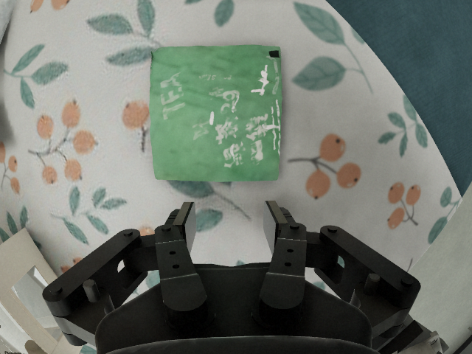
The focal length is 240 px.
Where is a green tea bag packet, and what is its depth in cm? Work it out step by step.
Position in the image: (212, 107)
Edge pixels: (149, 115), (281, 112)
Size in pixels = sqrt((281 - 149)**2 + (115 - 112)**2) = 132 px
Actual size ~ 9.2 cm
Distance from the camera = focal length * actual size / size in pixels = 240 * 9.2 / 132 = 16.7 cm
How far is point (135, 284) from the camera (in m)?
0.101
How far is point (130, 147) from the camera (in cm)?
16.9
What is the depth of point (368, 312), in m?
0.065
